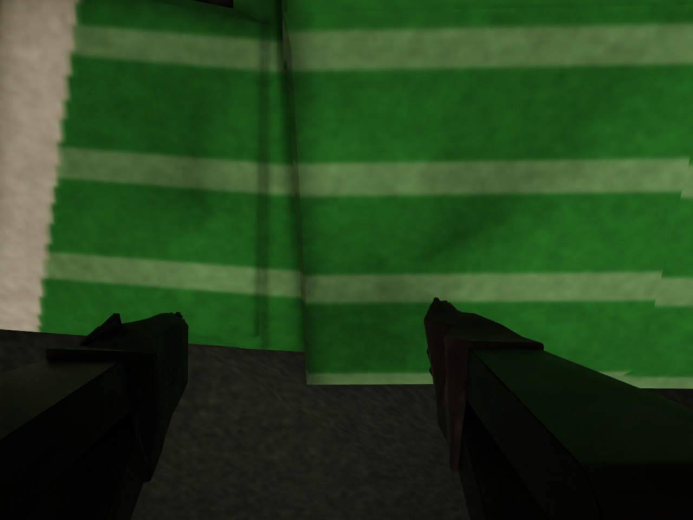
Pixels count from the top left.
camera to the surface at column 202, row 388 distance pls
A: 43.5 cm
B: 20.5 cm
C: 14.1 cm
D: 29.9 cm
B

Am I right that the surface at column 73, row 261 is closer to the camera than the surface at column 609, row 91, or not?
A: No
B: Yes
A

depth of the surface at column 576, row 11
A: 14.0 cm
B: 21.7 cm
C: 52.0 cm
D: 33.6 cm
A

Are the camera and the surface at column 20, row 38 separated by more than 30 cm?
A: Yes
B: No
B

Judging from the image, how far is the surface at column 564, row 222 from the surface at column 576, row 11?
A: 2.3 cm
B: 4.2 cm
B

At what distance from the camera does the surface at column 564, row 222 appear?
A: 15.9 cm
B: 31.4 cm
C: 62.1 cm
A

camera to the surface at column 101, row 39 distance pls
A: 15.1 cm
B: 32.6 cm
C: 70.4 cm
A

